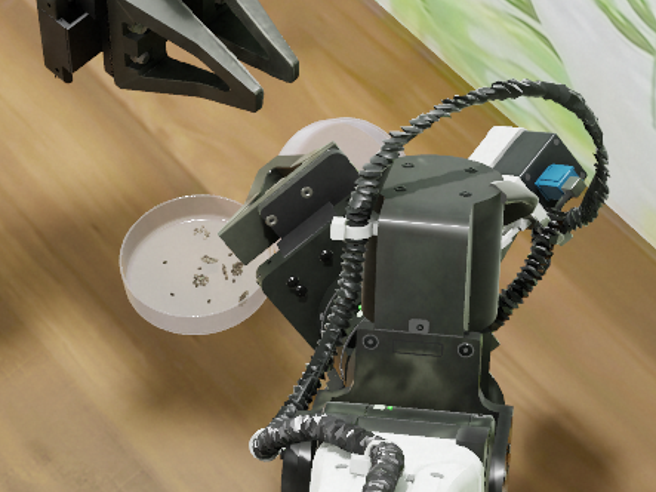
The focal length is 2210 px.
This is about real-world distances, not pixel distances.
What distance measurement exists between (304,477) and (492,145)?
0.232 m

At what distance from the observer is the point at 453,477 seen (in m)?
0.787

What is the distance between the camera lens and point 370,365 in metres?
0.883

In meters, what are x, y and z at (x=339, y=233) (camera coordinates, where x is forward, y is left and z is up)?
(0.868, -0.005, 0.005)

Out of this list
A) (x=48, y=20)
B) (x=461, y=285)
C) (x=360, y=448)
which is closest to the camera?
(x=360, y=448)

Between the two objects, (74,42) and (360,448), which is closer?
(360,448)

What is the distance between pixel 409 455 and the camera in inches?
31.42

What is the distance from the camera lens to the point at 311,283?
3.250ft

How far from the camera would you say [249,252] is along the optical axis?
100.7 centimetres

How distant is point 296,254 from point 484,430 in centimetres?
18.0

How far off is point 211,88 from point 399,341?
0.562ft

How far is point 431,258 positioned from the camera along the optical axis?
0.861 meters

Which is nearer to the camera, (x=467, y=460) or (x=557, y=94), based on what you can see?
(x=467, y=460)

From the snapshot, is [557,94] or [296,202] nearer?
[557,94]

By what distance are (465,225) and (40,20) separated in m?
0.241

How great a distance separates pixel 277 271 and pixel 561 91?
0.523 ft

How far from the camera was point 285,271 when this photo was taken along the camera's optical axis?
0.985 meters

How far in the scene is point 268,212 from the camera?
994 mm

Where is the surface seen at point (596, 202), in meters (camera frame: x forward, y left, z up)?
(0.965, -0.117, 0.019)

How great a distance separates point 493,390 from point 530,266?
76 millimetres

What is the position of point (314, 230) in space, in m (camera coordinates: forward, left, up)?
(0.986, 0.006, 0.007)

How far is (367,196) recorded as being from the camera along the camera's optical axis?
2.841 ft

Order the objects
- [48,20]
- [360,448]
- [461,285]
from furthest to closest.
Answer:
1. [48,20]
2. [461,285]
3. [360,448]
